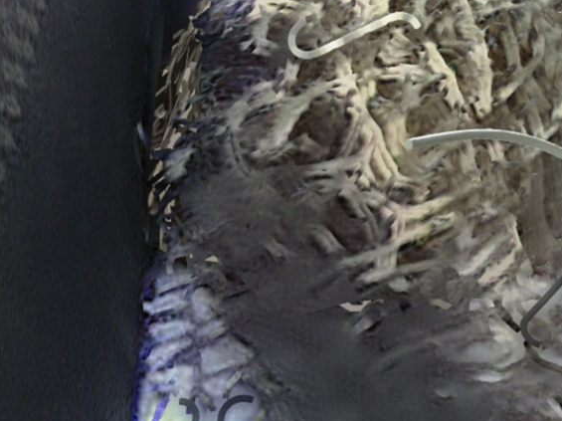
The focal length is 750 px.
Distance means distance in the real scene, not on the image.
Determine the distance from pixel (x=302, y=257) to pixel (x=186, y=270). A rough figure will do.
0.03 metres
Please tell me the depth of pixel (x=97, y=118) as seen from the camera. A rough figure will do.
0.17 metres
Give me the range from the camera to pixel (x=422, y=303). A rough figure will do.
0.18 metres
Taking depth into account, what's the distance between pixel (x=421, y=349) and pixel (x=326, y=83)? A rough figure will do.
0.07 metres
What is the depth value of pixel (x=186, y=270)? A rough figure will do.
0.20 metres
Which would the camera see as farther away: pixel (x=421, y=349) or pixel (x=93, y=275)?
pixel (x=421, y=349)
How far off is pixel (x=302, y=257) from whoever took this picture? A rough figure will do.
0.18 metres
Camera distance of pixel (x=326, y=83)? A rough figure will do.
0.17 metres
